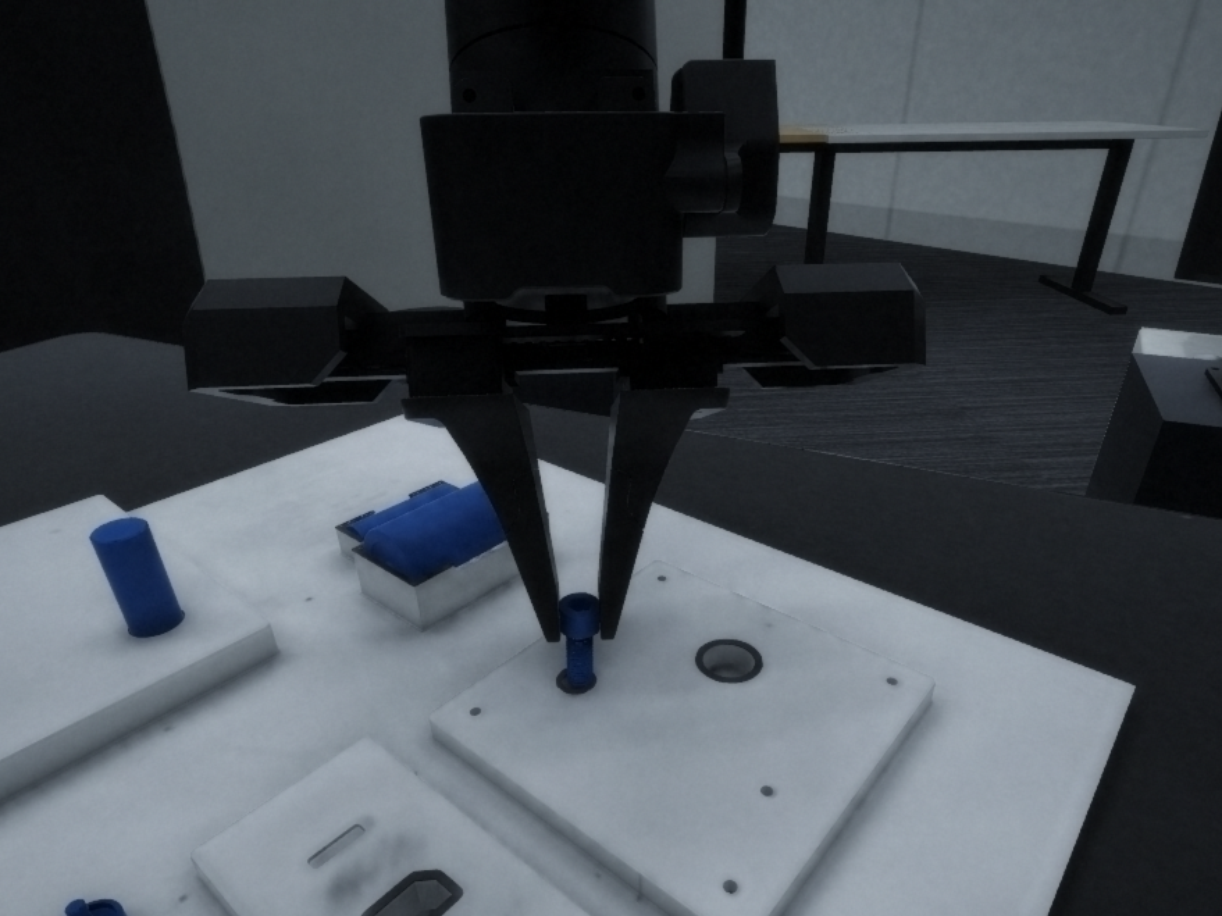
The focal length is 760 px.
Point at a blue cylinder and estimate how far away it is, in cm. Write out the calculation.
Pixel: (134, 556)
Opposite edges: (113, 519), (162, 633)
Size in pixels = √((162 - 113)² + (633 - 519)²) = 124 px
True size ≈ 4.0 cm
Depth = focal length · true size / size in pixels = 760 · 4.0 / 124 = 24.5 cm
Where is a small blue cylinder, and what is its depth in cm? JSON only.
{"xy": [580, 620], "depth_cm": 21.9}
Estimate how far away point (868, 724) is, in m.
0.22
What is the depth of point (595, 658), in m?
0.25
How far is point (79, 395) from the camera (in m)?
0.50
